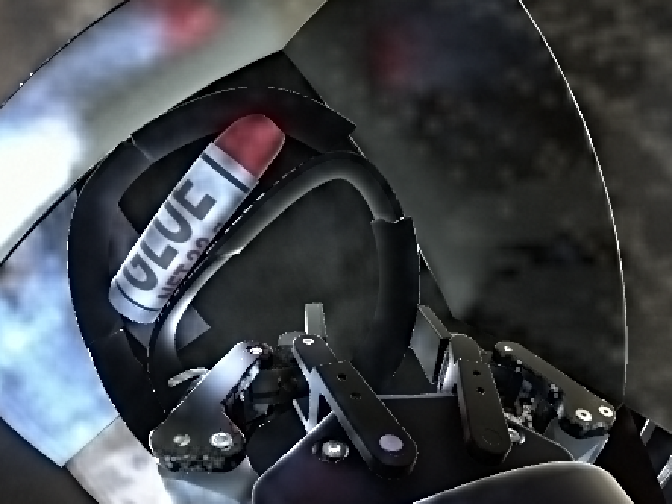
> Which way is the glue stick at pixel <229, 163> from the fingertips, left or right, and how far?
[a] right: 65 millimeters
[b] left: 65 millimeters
[b]
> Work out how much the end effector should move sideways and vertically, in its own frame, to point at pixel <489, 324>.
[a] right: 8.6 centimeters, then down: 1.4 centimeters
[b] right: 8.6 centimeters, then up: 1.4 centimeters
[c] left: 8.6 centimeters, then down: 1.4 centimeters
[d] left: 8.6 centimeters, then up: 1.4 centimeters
[a]
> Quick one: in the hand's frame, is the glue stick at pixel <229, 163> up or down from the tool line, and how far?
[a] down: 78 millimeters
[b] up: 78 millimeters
[b]
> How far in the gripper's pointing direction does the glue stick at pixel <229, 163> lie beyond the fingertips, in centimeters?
0.9 centimeters
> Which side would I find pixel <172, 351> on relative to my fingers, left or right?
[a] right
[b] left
[b]
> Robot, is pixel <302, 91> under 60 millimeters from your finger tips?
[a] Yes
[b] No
[b]
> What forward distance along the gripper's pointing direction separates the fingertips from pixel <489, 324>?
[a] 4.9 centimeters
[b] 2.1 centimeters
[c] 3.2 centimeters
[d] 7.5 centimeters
[b]
